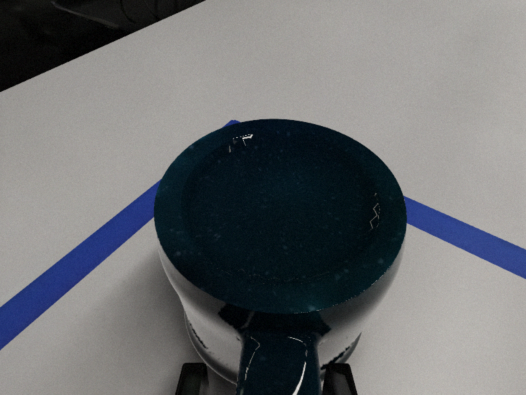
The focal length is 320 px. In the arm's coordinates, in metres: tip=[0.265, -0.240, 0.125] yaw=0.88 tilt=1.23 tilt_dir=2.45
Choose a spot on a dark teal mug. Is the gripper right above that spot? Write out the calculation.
Dark teal mug: at (256, 232)
Going straight down, the gripper lands at: (265, 392)
Error right in the image ~ -0.003 m
Error up in the image ~ 0.040 m
Image right, in the arm's axes = (cos(yaw), sin(yaw)) = (cos(0.88), sin(0.88)) = (0.637, 0.771)
Image up, in the arm's axes = (-sin(yaw), cos(yaw)) = (-0.771, 0.637)
Move = error right * image right + error up * image up = -0.003 * (0.637, 0.771) + 0.040 * (-0.771, 0.637) = (-0.033, 0.023) m
Target = tip + move = (0.265, -0.240) + (-0.033, 0.023) = (0.232, -0.217) m
Length of the move = sqrt((-0.033)**2 + 0.023**2) = 0.040 m
Lined up (within 0.02 m)? 0.040 >= 0.02, so no
